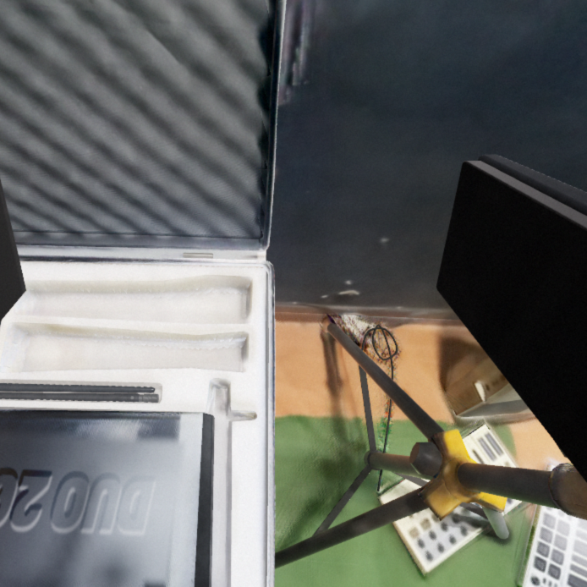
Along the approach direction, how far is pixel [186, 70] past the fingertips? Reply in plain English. Along where the gripper points, the separation between its tips and pixel [186, 70] is 34.5 cm.
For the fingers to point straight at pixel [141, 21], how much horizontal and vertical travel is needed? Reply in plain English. For the TCP to aim directly at pixel [141, 21], the required in-plane correction is 7.6 cm to the left and 4.5 cm up.
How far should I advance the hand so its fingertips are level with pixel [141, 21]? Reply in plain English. The fingertips would come level with pixel [141, 21] after a forward move of 33.1 cm.
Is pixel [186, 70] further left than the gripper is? Yes.
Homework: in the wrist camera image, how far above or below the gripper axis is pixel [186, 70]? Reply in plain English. Viewed through the wrist-mounted camera, pixel [186, 70] is displaced vertically from the gripper's boresight by 0.7 cm up.
